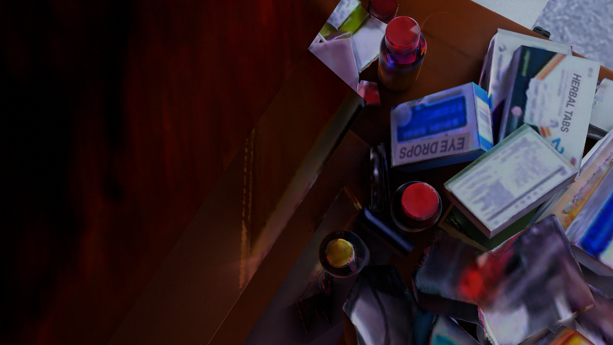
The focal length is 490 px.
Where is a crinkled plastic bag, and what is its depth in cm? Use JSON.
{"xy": [508, 288], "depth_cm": 40.1}
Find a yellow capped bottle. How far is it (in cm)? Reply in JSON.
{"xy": [351, 250], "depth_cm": 33.2}
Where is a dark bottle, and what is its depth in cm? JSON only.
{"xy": [406, 72], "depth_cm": 46.0}
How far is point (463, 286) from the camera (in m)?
0.411
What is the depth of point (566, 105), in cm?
42.7
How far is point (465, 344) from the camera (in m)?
0.435
